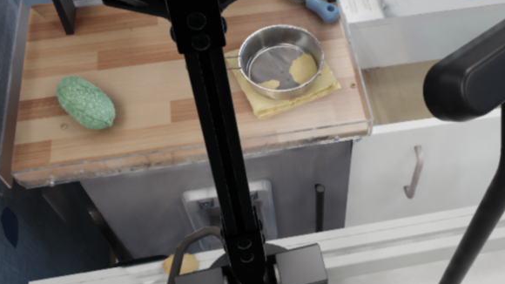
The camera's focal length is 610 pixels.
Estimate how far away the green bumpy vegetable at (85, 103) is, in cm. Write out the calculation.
Real size ≈ 4.2 cm
Edge pixels: (74, 119), (97, 87)
Apparent size = sqrt((97 - 74)^2 + (119 - 87)^2) = 39 px
Depth = focal length * real size / apparent size = 610 * 4.2 / 39 = 65.7 cm
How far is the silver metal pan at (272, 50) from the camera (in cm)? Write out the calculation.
Real size ≈ 9.8 cm
Edge pixels: (249, 35), (312, 86)
Apparent size = sqrt((312 - 249)^2 + (86 - 35)^2) = 81 px
Depth = focal length * real size / apparent size = 610 * 9.8 / 81 = 73.8 cm
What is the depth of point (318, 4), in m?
0.77
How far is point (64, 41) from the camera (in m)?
0.76
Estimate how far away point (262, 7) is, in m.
0.79
